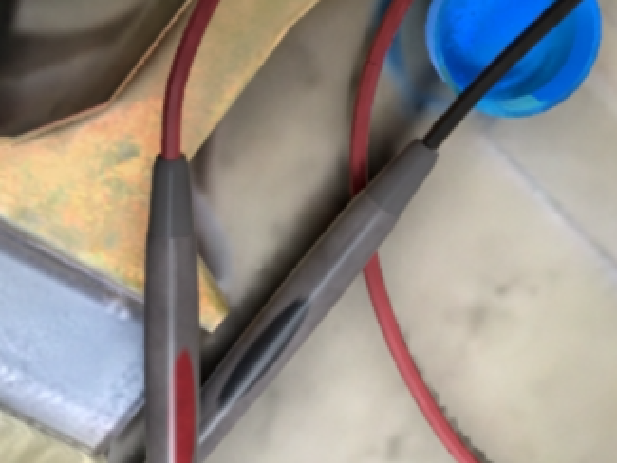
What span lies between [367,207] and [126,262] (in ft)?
0.15

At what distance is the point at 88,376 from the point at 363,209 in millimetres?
62

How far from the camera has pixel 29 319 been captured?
0.25m

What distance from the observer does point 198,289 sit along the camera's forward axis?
240 millimetres

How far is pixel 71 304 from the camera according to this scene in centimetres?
24.7

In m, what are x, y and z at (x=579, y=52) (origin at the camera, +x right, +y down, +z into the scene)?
(0.051, -0.034, 0.252)

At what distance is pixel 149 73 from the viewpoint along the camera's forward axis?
0.24 m

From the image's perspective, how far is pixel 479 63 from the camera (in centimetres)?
25.6

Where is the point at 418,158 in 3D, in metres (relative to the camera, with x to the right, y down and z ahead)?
(0.020, -0.014, 0.245)

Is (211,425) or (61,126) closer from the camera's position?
(61,126)

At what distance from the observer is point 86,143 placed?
0.783 ft

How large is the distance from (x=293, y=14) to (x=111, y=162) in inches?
1.70

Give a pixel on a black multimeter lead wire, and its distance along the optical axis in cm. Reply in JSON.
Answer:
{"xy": [458, 112], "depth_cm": 24.4}

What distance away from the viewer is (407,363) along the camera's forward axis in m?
0.27

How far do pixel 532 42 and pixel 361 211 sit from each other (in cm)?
4.4

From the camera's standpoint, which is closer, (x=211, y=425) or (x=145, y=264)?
(x=145, y=264)

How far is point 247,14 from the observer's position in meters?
0.24
